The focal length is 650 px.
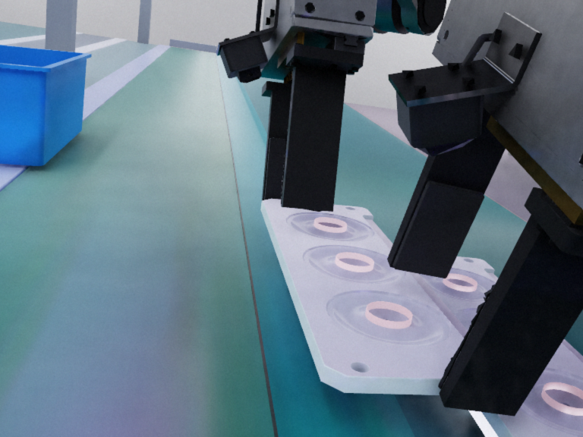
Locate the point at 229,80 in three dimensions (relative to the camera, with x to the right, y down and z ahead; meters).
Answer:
(-0.148, -0.333, 1.566)

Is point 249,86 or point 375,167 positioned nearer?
point 375,167

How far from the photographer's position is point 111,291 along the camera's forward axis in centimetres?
33.8

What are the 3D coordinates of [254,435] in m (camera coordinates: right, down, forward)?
(-0.013, 0.079, 0.237)

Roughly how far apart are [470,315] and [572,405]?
8.4 centimetres

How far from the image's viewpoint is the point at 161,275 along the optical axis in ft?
1.20

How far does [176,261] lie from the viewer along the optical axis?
391 mm

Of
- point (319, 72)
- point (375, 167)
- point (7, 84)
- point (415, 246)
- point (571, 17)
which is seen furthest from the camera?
point (375, 167)

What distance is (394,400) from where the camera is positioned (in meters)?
0.27

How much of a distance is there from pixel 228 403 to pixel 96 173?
354 mm

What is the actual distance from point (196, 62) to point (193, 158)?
1367 millimetres

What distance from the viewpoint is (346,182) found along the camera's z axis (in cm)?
67.1

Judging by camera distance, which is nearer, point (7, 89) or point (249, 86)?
point (7, 89)

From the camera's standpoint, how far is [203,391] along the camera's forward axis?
10.26 inches

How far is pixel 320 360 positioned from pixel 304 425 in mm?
29

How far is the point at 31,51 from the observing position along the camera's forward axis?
67.8 cm

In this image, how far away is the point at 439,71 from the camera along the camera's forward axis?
0.22 m
